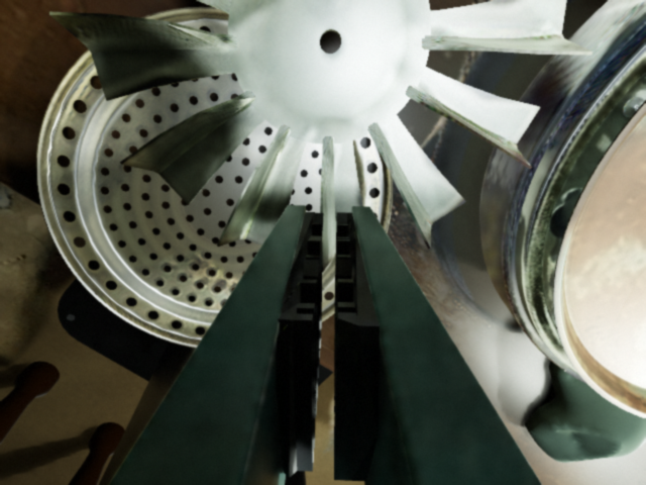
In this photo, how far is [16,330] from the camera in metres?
0.964

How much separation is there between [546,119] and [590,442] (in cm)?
22.3

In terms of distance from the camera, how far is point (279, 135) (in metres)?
0.078

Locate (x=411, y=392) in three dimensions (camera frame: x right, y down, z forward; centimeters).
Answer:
(0.7, 1.2, 2.6)

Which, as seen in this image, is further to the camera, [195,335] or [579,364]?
[195,335]

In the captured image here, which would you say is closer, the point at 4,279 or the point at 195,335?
the point at 195,335

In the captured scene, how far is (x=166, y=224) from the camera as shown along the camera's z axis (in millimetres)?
180

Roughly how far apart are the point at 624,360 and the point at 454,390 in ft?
0.589

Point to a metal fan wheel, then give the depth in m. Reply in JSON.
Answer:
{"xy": [391, 69], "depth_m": 0.073}

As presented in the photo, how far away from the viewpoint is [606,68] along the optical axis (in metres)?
0.115

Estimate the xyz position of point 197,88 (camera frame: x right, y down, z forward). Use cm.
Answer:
(-6.0, -7.3, 16.2)

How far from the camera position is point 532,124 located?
13.3 cm

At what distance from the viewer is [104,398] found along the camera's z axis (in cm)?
107.1

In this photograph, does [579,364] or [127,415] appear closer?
[579,364]

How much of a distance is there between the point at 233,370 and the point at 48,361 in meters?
1.309

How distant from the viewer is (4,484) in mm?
1123

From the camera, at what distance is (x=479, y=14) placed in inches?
2.81
